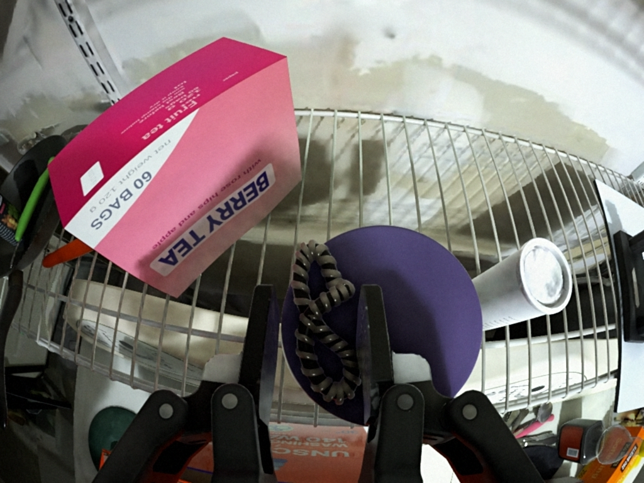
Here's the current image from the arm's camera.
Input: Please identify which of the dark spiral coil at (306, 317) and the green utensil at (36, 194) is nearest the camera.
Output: dark spiral coil
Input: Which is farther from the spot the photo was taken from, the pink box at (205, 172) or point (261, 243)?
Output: point (261, 243)
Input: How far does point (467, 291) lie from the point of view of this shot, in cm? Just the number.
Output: 11.3
